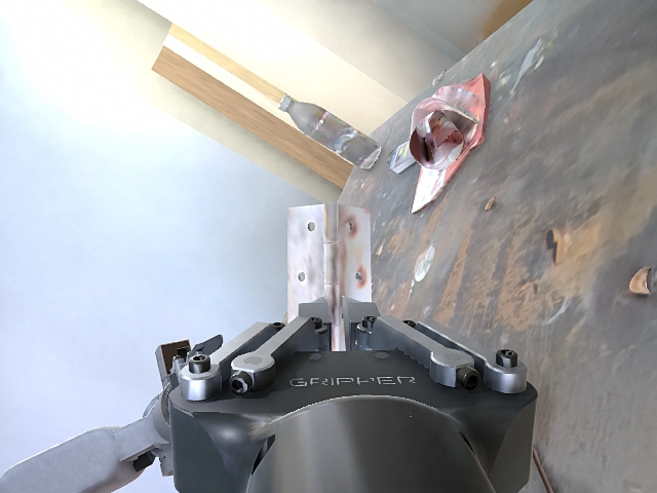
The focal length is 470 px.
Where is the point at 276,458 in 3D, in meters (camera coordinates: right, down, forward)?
(-0.009, 0.038, 0.084)

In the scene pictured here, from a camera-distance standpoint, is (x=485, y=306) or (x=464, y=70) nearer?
(x=485, y=306)

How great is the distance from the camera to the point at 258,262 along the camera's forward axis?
2.196 meters

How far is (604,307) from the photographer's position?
1.015 feet

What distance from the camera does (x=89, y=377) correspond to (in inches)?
75.16

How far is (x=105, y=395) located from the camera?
1.920 meters

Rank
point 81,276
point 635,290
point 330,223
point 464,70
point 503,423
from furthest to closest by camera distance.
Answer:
point 81,276
point 464,70
point 635,290
point 330,223
point 503,423

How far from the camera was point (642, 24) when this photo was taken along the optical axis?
418 mm

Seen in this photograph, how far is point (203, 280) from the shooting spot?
210.4 centimetres

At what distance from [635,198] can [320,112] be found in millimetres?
693

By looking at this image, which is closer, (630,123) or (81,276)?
(630,123)

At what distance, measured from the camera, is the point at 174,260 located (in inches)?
81.54

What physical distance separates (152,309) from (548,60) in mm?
1851

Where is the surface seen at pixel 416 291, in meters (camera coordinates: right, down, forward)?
(0.102, 0.052, 0.551)

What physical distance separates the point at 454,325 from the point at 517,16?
489 millimetres

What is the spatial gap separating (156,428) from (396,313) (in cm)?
32.1

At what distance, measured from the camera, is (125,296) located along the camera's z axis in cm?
198.9
